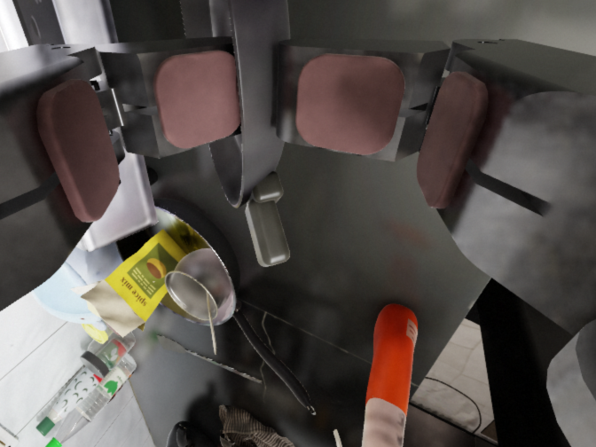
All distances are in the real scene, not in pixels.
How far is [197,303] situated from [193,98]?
0.442 meters

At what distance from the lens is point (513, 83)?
2.09 inches

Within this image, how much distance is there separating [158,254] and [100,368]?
518 mm

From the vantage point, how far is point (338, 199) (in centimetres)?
34.0

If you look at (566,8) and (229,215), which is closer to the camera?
(566,8)

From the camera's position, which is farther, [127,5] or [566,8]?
[127,5]

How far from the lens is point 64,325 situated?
0.737 meters

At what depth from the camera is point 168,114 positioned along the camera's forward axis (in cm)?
8.2

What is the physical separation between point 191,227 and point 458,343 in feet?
5.071

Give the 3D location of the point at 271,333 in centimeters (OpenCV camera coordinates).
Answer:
(-5.6, 18.5, 55.1)

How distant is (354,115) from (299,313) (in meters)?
0.433

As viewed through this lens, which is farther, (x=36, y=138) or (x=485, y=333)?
(x=485, y=333)

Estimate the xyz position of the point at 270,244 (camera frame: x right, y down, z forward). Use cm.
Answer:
(-1.5, 0.8, 14.1)

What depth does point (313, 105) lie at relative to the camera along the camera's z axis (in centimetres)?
9.2

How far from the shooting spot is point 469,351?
1.572 meters

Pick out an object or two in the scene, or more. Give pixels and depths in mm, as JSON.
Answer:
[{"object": "yellow open carton", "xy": [106, 304], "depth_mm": 396}, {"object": "orange spray bottle", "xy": [378, 430], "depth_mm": 315}]

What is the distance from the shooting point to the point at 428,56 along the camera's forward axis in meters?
0.080

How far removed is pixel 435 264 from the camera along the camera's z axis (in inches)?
13.74
